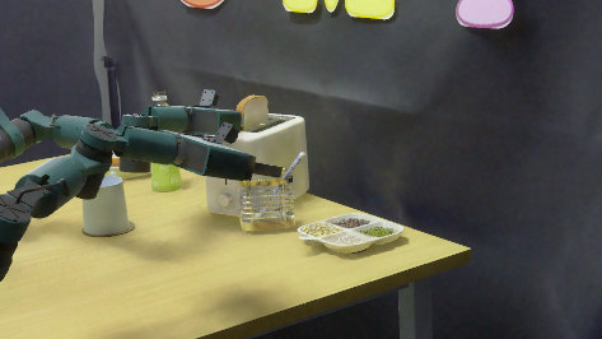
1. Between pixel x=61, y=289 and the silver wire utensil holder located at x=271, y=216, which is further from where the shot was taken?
silver wire utensil holder located at x=271, y=216
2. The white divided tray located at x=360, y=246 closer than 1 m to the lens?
no
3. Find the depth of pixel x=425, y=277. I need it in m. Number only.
1.86
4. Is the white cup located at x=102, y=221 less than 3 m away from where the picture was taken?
yes
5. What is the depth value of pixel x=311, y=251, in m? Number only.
1.94
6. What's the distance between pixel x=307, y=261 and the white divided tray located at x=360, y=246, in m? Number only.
0.10
